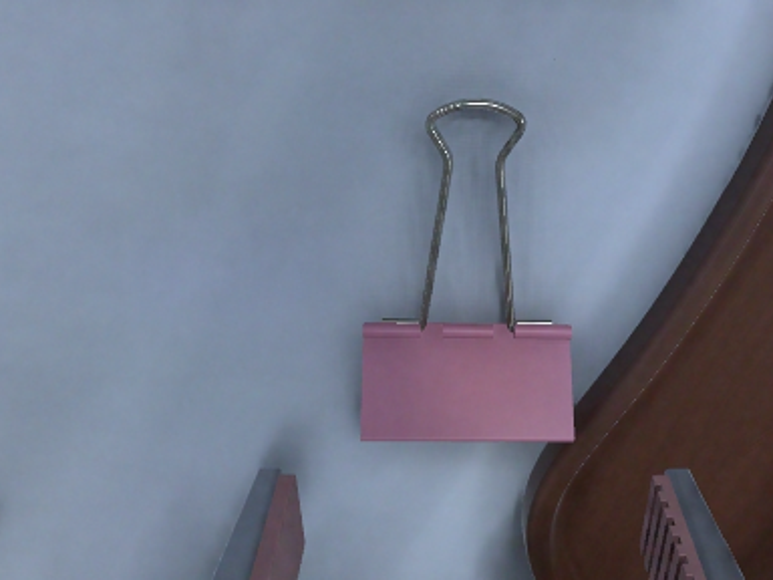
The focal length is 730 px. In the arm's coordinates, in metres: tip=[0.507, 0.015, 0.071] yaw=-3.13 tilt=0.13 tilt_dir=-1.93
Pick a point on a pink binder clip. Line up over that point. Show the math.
Pink binder clip: pixel (443, 375)
Going straight down, the gripper lands at: (463, 417)
Gap right in the picture ≈ -0.005 m
Gap up in the picture ≈ 0.008 m
Picture right, in the arm's axes = (cos(yaw), sin(yaw)) = (cos(-3.13), sin(-3.13)) = (-1.000, -0.012)
Picture up, in the arm's axes = (-sin(yaw), cos(yaw)) = (0.012, -1.000)
Move = gap right × picture right + gap up × picture up = -0.005 × (-1.000, -0.012) + 0.008 × (0.012, -1.000) = (0.005, -0.008) m
New position = tip + move = (0.507, 0.015) + (0.005, -0.008) = (0.512, 0.007) m
Length of the move = √(0.005² + (-0.008)²) = 0.009 m
Lined up before moving (within 0.02 m)? 0.009 < 0.02, so yes
